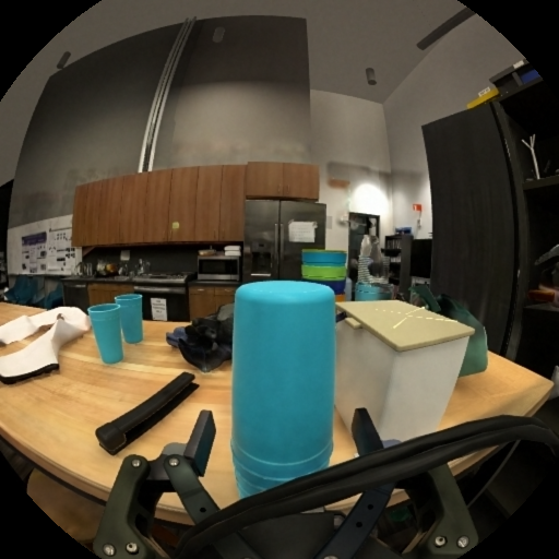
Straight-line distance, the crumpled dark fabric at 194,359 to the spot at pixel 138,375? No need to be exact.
roughly 12 cm

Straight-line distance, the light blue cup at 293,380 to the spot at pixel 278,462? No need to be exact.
roughly 6 cm

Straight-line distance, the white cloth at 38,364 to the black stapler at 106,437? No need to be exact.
roughly 32 cm

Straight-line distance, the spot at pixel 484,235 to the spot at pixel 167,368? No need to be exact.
roughly 105 cm

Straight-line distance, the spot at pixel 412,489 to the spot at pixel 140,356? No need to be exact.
roughly 52 cm

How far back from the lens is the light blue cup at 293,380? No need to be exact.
Close to 10 cm.

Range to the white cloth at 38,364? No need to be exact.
Roughly 25 cm from the viewpoint.

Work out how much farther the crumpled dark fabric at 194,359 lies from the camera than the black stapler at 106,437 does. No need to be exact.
About 22 cm further away.

